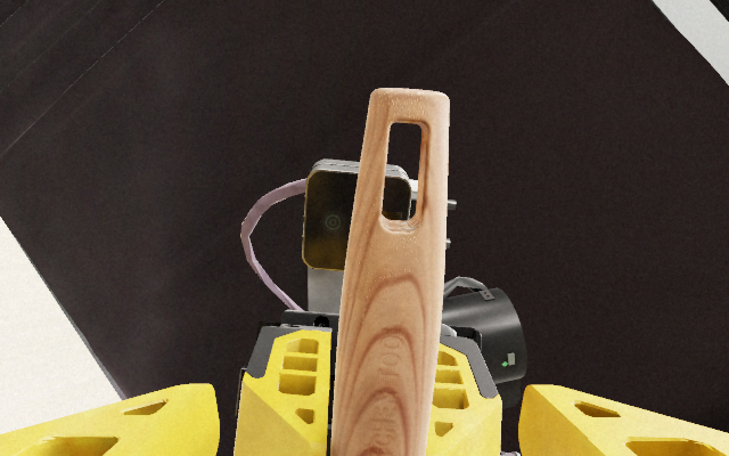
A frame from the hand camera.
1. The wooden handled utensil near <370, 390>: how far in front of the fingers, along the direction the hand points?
Still 1.3 cm.
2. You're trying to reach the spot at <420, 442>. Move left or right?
I'd say right.
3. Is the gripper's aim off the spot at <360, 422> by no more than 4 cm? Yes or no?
Yes.
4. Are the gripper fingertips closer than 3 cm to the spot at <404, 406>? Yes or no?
Yes.
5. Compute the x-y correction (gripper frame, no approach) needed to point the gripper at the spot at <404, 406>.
To center the spot at <404, 406> on the tool axis, the gripper moves 0.9 cm right and 1.2 cm down.
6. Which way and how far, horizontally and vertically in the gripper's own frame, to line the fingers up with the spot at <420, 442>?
The gripper should go 1.3 cm right and 2.3 cm down.
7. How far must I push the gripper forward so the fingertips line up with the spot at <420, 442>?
Roughly 1.2 cm.
